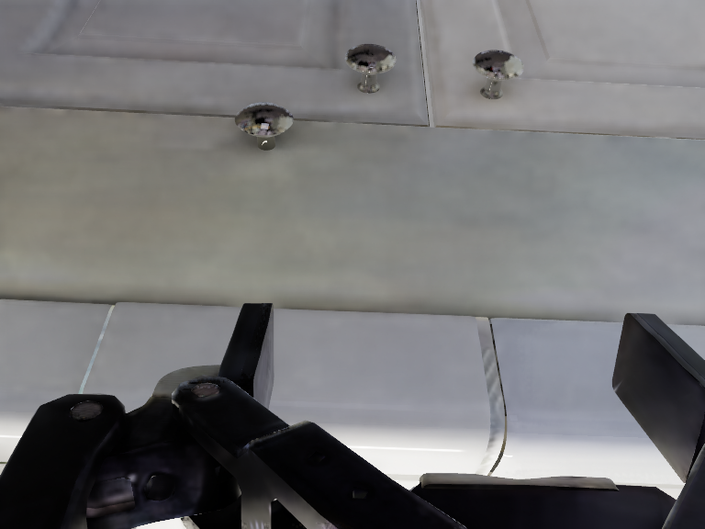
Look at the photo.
How far vertically does pixel (69, 163) sit from the gripper's forward line, in the gripper's own frame?
=> up: 0.3 centimetres
In which lateral direction, left or right, does pixel (69, 163) sit relative to the gripper?
=> left
Left or right: which way must the jaws travel to line up with pixel (104, 286)?
=> left
What about pixel (435, 151), within 33 centimetres of the jaw tips?
=> yep
